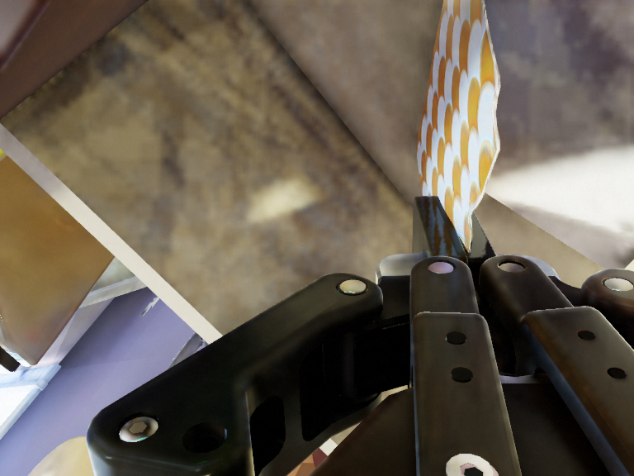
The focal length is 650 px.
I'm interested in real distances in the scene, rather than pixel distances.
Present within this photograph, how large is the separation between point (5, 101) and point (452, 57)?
3.44 inches

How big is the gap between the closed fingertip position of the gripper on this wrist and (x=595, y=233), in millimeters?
42

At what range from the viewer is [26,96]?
0.143 m

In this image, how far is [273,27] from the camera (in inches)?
7.84

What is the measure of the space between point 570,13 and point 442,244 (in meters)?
0.052

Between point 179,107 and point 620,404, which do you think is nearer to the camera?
point 620,404

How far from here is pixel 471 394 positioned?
0.284 ft

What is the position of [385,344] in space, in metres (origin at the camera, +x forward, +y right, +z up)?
(0.122, 0.013, -0.020)

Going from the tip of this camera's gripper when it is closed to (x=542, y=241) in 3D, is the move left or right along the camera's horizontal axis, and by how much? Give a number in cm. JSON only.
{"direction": "right", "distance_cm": 4.0}

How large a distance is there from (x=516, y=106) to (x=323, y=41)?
0.065 meters

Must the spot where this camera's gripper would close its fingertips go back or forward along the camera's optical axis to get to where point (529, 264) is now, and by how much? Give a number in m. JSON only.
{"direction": "back", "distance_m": 0.046}

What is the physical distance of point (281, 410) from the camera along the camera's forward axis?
11.0 cm

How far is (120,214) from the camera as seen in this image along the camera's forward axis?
15.7 centimetres

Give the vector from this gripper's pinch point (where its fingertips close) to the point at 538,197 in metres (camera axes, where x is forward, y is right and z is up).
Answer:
(0.005, 0.028, 0.011)

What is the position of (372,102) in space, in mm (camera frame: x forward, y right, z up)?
(202, 17, 42)

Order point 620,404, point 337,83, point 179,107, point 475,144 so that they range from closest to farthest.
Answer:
point 620,404, point 475,144, point 179,107, point 337,83

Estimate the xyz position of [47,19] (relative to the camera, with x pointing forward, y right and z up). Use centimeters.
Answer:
(8.3, -3.4, 2.8)

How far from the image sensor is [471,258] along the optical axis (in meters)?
0.136

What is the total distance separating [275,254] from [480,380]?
103 mm

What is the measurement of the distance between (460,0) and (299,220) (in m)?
0.087

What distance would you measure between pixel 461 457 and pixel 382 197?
5.82 inches

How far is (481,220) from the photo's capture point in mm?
216

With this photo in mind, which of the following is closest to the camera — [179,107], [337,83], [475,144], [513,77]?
[475,144]

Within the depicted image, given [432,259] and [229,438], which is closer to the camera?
[229,438]

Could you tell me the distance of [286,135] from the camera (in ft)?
0.644

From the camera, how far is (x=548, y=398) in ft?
0.314

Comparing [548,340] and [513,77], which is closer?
[548,340]
